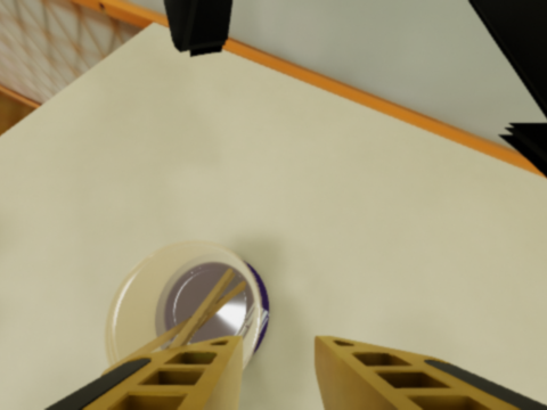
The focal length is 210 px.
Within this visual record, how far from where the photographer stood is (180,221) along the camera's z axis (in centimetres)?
26.0

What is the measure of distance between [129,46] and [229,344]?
1.705 ft

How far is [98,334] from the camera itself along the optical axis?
20.5cm

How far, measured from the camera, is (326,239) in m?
0.273

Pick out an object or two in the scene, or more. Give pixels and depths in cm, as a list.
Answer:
- wooden stick (195, 318): 15.9 cm

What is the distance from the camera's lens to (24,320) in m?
0.201

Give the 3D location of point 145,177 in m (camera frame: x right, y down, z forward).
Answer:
(-0.173, -0.038, 0.278)

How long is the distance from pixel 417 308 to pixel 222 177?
28.4cm

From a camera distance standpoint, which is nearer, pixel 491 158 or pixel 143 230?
pixel 143 230

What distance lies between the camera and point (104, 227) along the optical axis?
0.246 metres

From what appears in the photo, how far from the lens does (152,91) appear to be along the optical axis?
0.338 meters

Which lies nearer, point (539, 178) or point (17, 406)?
point (17, 406)

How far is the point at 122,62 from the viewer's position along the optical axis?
358 mm

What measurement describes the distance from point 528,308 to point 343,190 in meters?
0.249

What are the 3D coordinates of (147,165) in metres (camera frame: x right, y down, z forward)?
(-0.174, -0.055, 0.285)

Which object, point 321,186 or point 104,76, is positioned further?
point 104,76

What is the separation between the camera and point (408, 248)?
0.282 metres

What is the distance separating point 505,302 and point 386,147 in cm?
23.9
